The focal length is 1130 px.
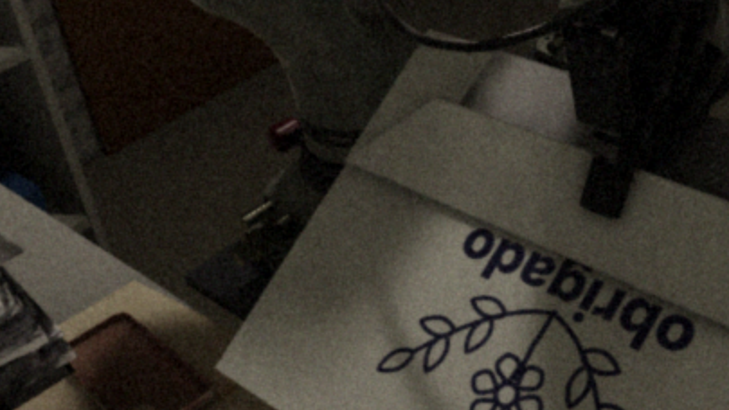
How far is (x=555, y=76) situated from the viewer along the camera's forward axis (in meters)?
0.64

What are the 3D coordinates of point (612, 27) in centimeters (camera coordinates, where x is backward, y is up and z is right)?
(-50.6, 8.0, 11.3)

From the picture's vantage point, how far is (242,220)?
1027mm

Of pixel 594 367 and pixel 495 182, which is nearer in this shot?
pixel 594 367

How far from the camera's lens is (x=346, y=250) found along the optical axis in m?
0.66

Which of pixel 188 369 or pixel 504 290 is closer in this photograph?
pixel 504 290

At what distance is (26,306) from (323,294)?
9.69 inches

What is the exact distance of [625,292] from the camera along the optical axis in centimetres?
56.5

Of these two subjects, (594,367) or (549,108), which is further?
(549,108)

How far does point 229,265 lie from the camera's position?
3.554 ft

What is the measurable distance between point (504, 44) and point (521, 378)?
0.17 metres

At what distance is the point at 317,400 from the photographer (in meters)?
0.63

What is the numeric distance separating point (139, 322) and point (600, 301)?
0.57 m

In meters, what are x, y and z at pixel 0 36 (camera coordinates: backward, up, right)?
(-2.209, 0.328, -0.708)

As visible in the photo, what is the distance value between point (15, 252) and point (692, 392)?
0.48 m

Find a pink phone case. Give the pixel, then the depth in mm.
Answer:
[134,387], 979 mm

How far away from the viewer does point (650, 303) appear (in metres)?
0.56

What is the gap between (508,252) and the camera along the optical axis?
609 millimetres
